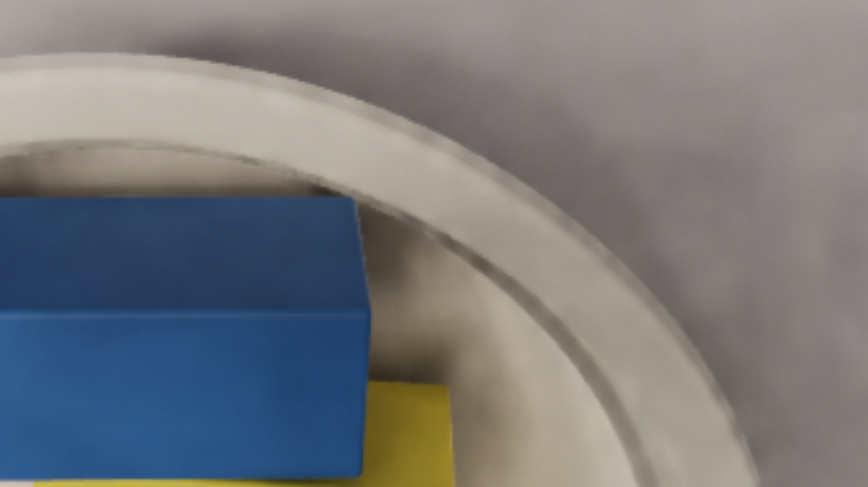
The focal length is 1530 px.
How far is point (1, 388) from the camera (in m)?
0.198
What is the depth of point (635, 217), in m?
0.224
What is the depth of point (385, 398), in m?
0.228
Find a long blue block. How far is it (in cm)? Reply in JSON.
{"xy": [143, 375], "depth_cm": 19.8}
